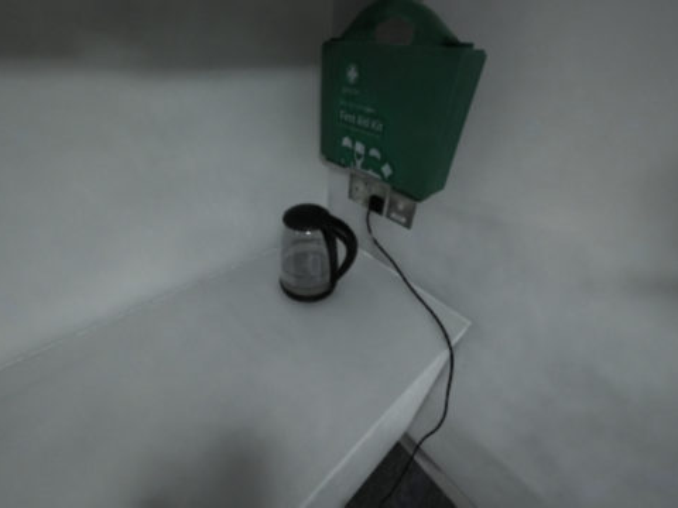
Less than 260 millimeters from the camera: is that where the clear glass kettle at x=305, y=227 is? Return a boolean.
False

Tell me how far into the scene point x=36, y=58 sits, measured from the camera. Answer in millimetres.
378 millimeters.

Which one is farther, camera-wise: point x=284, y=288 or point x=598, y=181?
Point x=284, y=288.

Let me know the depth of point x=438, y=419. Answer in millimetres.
960 millimeters.

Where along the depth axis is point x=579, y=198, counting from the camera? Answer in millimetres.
436 millimeters.

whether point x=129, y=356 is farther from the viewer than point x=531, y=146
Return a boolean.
True

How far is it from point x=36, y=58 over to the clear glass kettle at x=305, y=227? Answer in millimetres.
484 millimeters.

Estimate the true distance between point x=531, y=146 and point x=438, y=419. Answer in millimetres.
927 millimeters.

